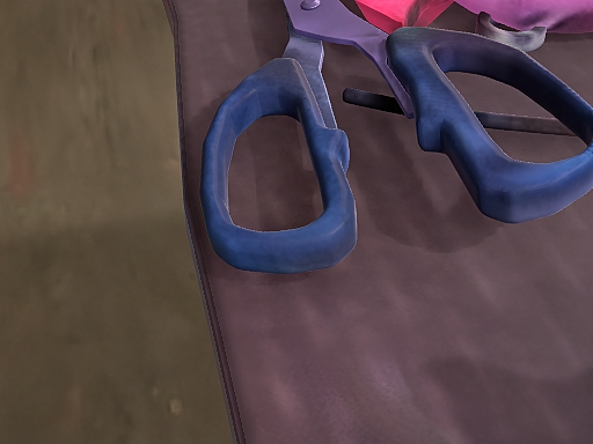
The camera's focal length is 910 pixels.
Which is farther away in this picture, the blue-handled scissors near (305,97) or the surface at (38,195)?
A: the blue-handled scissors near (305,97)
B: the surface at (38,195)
B
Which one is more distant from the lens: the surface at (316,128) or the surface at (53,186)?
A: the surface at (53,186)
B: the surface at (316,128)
A
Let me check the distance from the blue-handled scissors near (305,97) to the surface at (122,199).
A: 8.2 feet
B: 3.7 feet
B
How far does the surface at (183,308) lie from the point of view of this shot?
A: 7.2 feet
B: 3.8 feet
B
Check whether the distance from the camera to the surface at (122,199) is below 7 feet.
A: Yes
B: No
A
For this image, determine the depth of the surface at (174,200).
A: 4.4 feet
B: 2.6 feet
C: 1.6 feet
A
